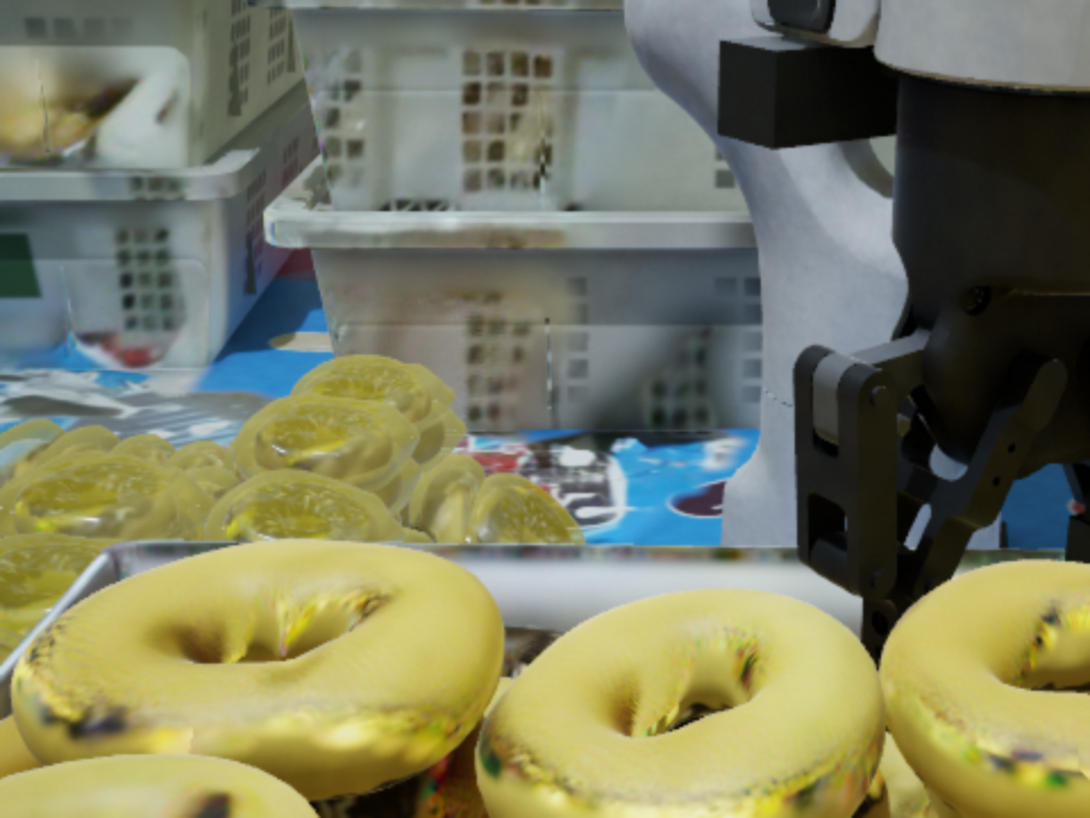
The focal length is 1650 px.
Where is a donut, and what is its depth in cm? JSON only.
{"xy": [284, 630], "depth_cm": 33.5}
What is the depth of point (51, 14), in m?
1.220
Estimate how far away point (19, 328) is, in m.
1.309
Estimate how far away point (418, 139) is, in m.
1.130
